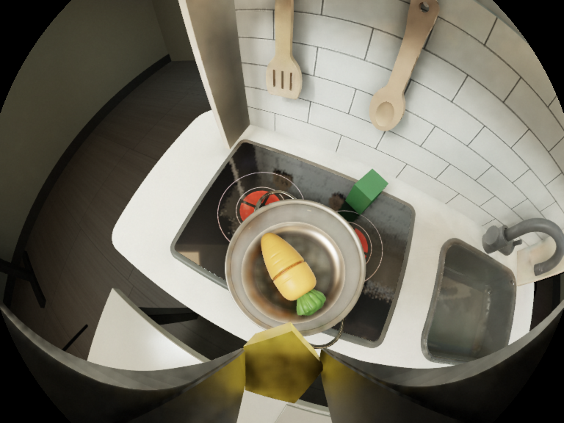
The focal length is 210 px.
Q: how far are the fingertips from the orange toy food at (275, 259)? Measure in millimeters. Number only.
103
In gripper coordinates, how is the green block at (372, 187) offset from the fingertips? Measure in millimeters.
102 right, then 66 up, then 148 forward
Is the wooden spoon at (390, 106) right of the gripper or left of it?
right
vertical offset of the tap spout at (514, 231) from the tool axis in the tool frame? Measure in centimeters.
2.4 up
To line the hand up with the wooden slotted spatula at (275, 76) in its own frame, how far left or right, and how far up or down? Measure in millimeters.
7 left, then 189 up
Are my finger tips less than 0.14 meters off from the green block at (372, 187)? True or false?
false
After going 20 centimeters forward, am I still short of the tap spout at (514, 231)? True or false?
false
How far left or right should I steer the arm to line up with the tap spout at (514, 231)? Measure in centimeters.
34.2 right
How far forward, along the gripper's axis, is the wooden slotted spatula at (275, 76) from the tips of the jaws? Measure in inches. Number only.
6.0
